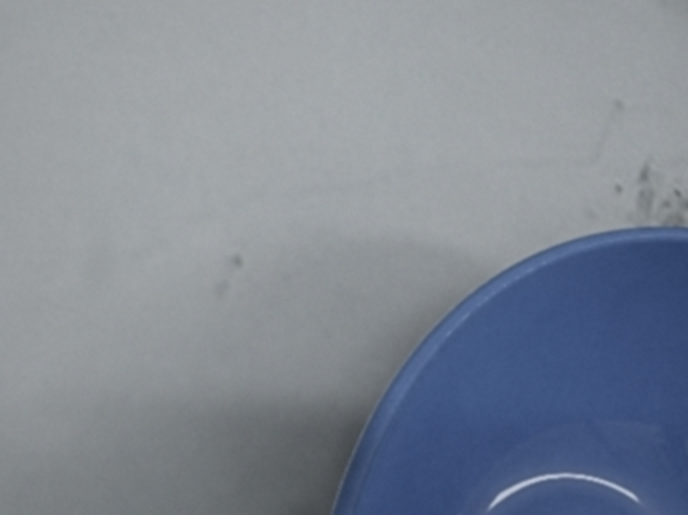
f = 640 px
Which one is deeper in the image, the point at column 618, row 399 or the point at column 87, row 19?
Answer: The point at column 87, row 19
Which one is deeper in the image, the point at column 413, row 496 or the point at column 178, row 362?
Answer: The point at column 178, row 362
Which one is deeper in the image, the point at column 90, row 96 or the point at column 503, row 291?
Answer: The point at column 90, row 96
